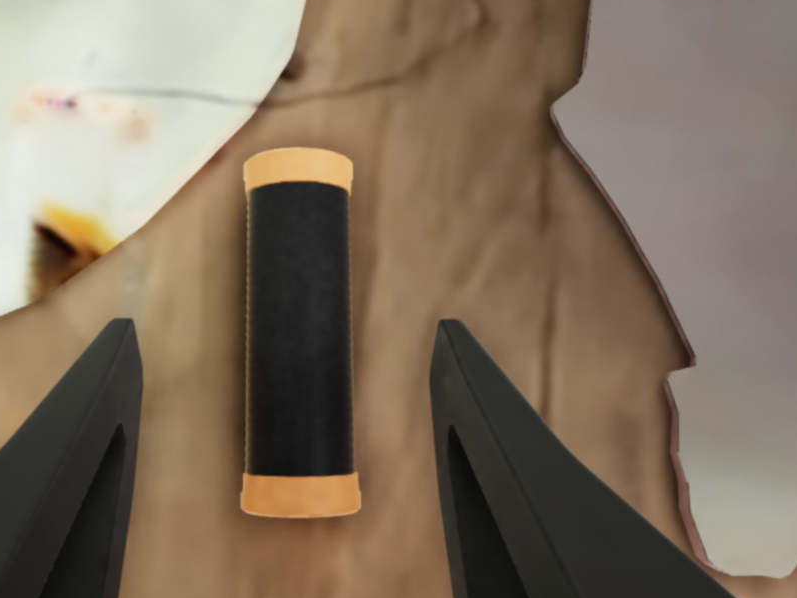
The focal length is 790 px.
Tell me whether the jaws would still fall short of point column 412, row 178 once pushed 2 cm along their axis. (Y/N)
Y
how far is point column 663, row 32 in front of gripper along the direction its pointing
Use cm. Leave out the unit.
5.9
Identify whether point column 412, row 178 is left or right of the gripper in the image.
right
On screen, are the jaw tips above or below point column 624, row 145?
below
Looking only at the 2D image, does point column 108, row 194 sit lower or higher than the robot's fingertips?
higher
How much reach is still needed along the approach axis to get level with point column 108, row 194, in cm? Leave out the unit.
3.4
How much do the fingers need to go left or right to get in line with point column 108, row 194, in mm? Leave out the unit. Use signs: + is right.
-33
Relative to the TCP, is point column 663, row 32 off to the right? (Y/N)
Y
